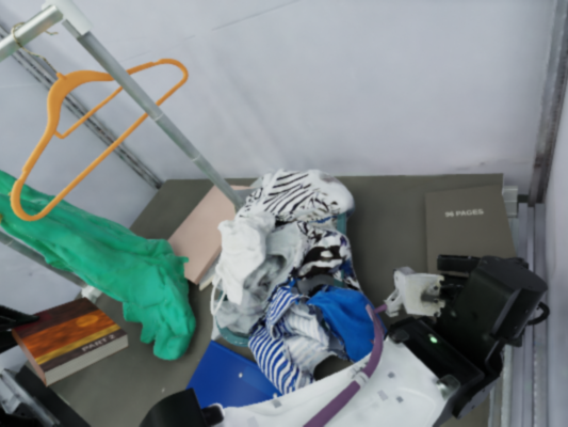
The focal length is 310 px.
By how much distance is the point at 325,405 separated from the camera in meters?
0.21

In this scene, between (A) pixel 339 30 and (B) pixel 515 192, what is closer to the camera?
(A) pixel 339 30

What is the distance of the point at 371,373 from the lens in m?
0.23

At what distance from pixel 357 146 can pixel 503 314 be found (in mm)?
506

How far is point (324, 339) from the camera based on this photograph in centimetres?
44.9

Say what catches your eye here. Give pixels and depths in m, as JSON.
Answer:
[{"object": "white cloth", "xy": [238, 253], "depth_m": 0.533}, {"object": "green cloth", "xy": [141, 267], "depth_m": 0.747}, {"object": "dark teal basket", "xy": [234, 336], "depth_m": 0.538}, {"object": "orange hanger", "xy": [53, 110], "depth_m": 0.512}]

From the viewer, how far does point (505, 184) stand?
63.7 cm

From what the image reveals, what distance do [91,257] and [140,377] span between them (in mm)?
283

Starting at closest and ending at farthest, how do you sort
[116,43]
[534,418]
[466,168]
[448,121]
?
[534,418], [448,121], [466,168], [116,43]

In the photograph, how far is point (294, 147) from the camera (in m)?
0.81

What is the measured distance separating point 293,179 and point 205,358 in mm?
406

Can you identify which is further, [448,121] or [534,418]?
[448,121]

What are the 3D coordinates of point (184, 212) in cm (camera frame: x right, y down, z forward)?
(-32.7, -0.2, 104.7)

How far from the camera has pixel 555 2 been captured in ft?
1.21

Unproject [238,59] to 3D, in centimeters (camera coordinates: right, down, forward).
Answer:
(-9.5, -32.2, 66.0)

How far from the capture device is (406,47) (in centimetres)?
50.6

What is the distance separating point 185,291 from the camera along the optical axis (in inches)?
29.69

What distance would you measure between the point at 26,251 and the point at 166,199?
44.0cm
